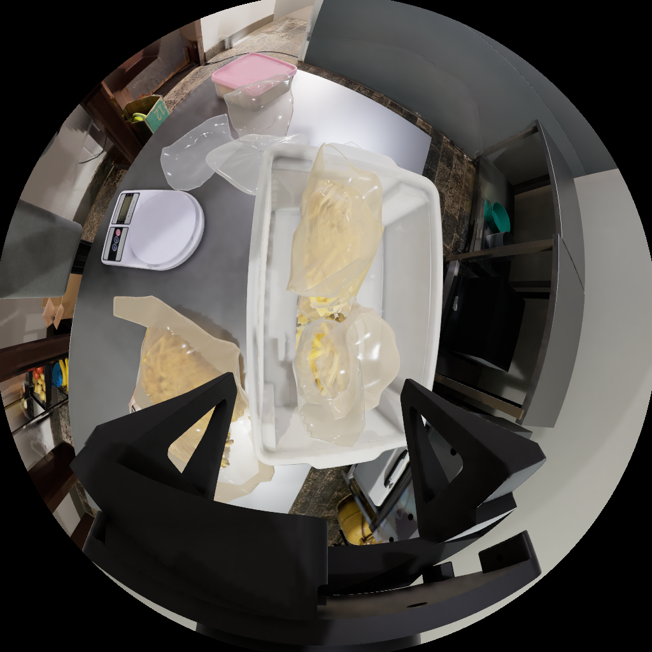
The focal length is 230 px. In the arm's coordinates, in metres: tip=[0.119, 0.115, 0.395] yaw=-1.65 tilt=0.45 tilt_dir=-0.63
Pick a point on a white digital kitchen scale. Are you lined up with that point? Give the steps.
White digital kitchen scale: at (144, 241)
Where the gripper would land: (280, 325)
Gap right in the picture ≈ -0.263 m
Gap up in the picture ≈ 0.149 m
Picture right, in the arm's axes = (cos(yaw), sin(yaw)) = (cos(-1.65), sin(-1.65)) = (-0.079, -0.997)
Picture up, in the arm's axes = (-sin(yaw), cos(yaw)) = (0.997, -0.079)
Move = gap right × picture right + gap up × picture up = -0.263 × (-0.079, -0.997) + 0.149 × (0.997, -0.079) = (0.169, 0.250) m
New position = tip + move = (0.119, 0.115) + (0.169, 0.250) = (0.288, 0.365) m
Distance to move = √(0.169² + 0.250²) = 0.302 m
Lined up (within 0.02 m)? 0.302 ≥ 0.02, so no
